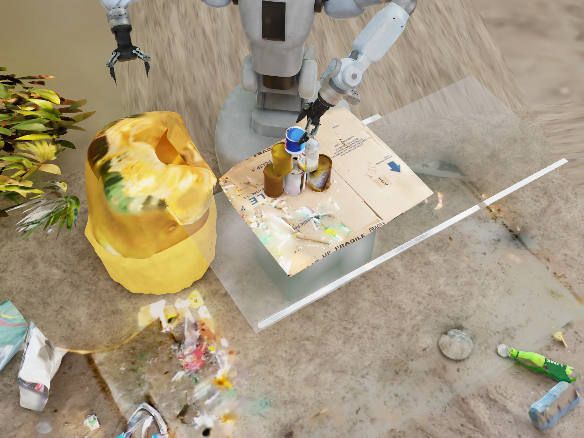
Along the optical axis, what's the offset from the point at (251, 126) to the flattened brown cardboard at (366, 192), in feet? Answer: -1.4 ft
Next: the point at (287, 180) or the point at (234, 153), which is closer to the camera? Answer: the point at (287, 180)
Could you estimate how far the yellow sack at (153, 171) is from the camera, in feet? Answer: 8.5 ft
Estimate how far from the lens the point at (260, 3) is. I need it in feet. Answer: 8.3 ft
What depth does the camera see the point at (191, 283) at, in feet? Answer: 9.9 ft
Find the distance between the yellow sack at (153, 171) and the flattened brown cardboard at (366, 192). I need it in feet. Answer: 2.4 ft
